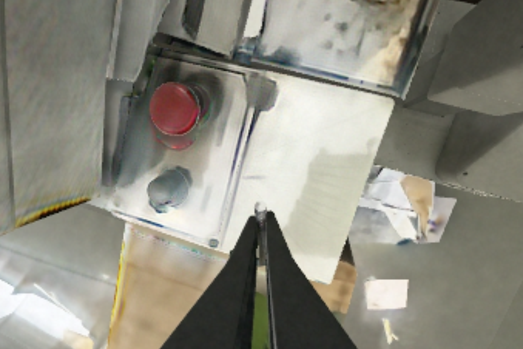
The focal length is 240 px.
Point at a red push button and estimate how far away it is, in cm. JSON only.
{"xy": [184, 107], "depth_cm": 16.9}
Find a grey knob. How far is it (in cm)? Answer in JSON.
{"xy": [168, 187], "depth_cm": 18.7}
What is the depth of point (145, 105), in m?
0.200
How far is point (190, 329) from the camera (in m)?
0.055
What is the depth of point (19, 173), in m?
0.136
